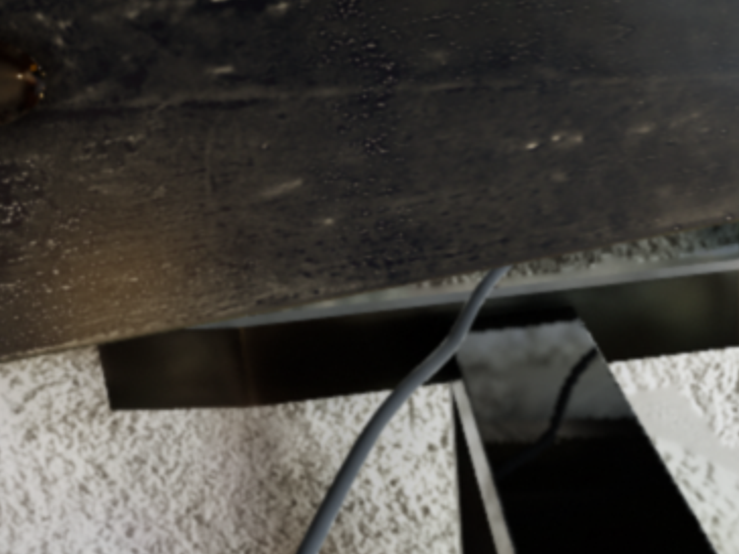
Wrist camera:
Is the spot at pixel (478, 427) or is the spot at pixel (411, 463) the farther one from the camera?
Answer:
spot at pixel (411, 463)
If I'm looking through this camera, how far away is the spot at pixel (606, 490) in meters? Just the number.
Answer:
0.614
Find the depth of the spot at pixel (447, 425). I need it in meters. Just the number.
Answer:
1.039
